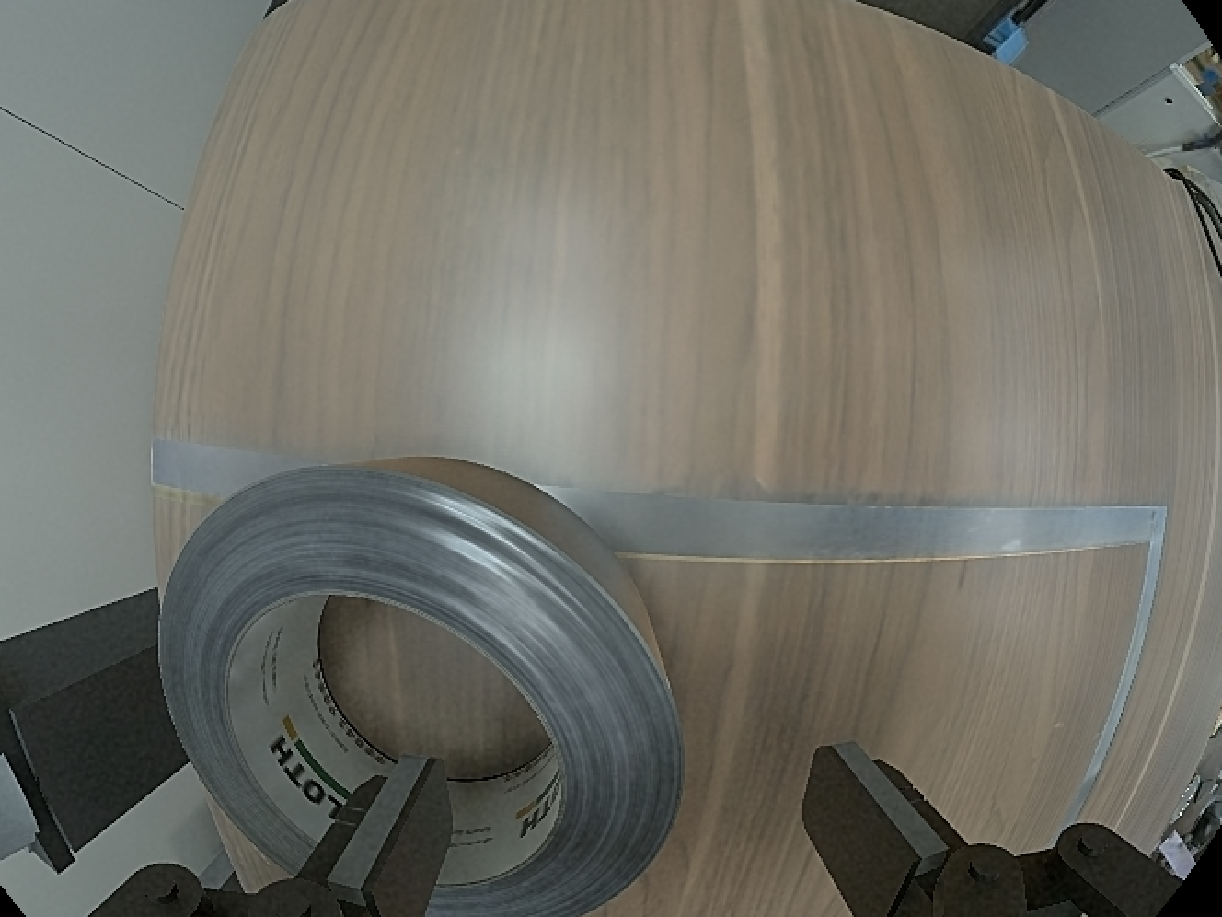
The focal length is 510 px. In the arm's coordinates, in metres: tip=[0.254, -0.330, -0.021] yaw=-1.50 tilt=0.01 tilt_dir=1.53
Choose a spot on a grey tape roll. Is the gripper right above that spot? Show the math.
Grey tape roll: at (269, 755)
Where the gripper would land: (629, 769)
Offset right in the picture ≈ -0.096 m
Offset up in the picture ≈ -0.018 m, ignoring height (the point only appears above the landing spot because of the viewpoint)
Picture right, in the arm's axes = (cos(yaw), sin(yaw)) = (cos(-1.50), sin(-1.50)) = (0.071, -0.997)
Picture up, in the arm's axes = (-sin(yaw), cos(yaw)) = (0.997, 0.071)
Move = offset right × picture right + offset up × picture up = -0.096 × (0.071, -0.997) + (-0.018) × (0.997, 0.071) = (-0.025, 0.094) m
Goal = tip + move = (0.254, -0.330) + (-0.025, 0.094) = (0.229, -0.236) m
Distance to move = √((-0.025)² + 0.094²) = 0.097 m
Lined up (within 0.02 m)? 0.097 ≥ 0.02, so no
